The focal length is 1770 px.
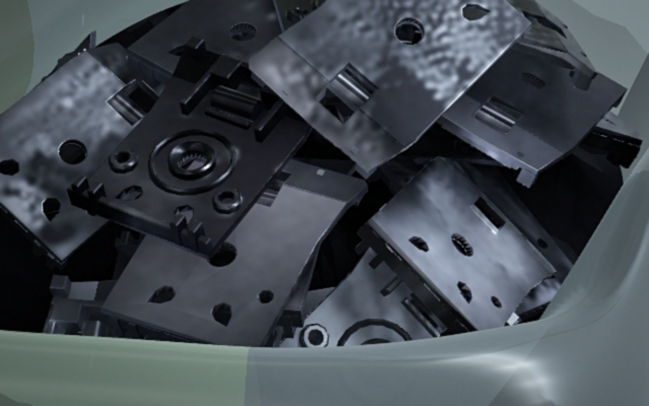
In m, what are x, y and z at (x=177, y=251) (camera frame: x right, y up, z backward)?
(-0.032, -0.010, -0.383)

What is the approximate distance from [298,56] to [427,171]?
0.137 feet

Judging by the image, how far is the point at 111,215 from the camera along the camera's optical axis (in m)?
0.39

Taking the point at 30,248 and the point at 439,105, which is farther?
the point at 30,248

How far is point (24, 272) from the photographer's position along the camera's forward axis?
41.1cm

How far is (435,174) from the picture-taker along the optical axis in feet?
1.34

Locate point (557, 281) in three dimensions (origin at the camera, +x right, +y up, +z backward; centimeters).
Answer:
(5.6, -1.9, -42.8)

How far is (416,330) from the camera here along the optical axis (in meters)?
0.40

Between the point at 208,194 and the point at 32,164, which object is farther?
the point at 32,164

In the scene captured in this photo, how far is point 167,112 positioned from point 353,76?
0.165 ft

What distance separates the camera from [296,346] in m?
0.39

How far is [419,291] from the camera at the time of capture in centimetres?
38.0

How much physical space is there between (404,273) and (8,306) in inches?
3.71

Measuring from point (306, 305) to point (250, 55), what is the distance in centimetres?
6.2

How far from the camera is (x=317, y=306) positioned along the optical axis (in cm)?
39.4

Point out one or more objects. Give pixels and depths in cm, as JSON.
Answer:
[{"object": "flat plate", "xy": [377, 133], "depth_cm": 38.7}]

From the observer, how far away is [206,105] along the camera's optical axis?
0.41 metres
